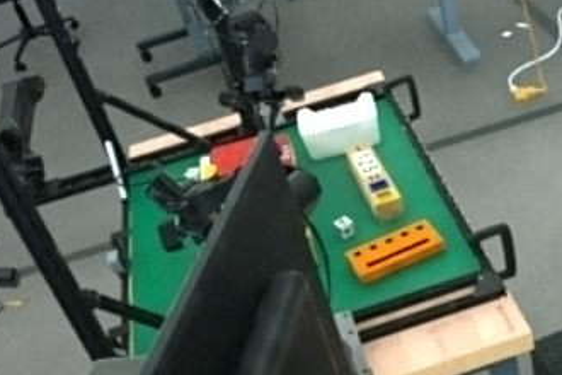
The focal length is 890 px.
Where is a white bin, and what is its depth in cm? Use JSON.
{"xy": [317, 135], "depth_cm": 219.0}
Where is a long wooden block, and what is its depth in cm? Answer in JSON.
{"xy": [378, 190], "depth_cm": 198.6}
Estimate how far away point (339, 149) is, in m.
2.228
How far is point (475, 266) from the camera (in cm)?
178.3
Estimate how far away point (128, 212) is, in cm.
223.4
